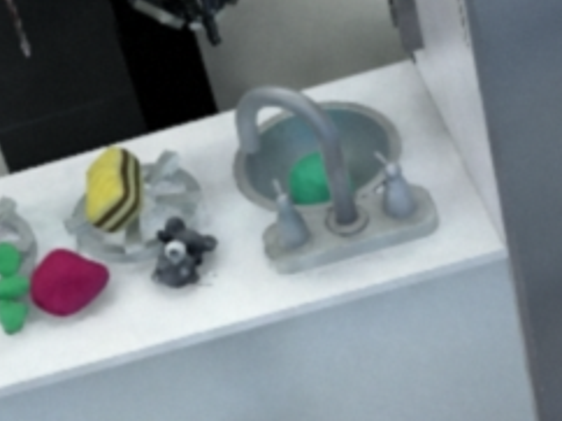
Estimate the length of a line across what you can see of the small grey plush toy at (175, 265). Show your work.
Real size ≈ 5.7 cm
Edges: (168, 285), (190, 229)
Size in the image = √((190 - 168)² + (285 - 229)²) = 60 px
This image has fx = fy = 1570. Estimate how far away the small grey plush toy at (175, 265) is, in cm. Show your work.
Depth = focal length · real size / size in the image = 1570 · 5.7 / 60 = 149.2 cm
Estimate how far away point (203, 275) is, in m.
1.452
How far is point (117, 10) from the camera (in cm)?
185.2
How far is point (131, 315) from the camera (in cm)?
143.6
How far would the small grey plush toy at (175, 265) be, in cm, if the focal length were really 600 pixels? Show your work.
Depth = focal length · real size / size in the image = 600 · 5.7 / 60 = 57.0 cm
